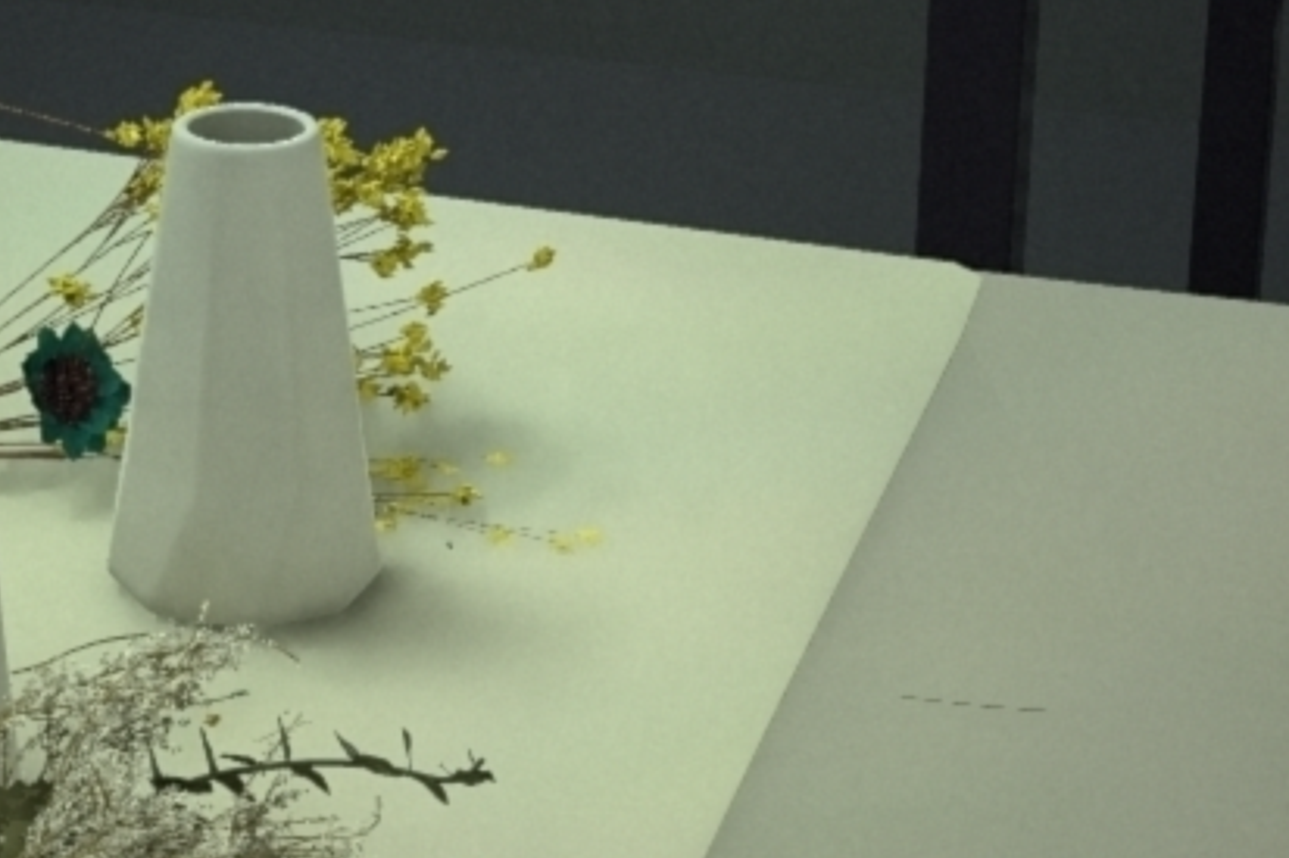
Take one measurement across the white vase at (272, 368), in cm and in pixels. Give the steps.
Physical size ≈ 6.1 cm
Endpoints: (137, 350), (355, 380)
Apparent size = √((355 - 137)² + (380 - 350)²) = 220 px
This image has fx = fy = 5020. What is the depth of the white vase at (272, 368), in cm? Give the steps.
Distance from the camera = focal length · physical size / apparent size = 5020 · 6.1 / 220 = 139.2 cm
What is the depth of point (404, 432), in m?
1.540
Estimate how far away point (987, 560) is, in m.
1.464
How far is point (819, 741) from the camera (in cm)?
134.4
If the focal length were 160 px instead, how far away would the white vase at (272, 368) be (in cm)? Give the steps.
Distance from the camera = focal length · physical size / apparent size = 160 · 6.1 / 220 = 4.4 cm
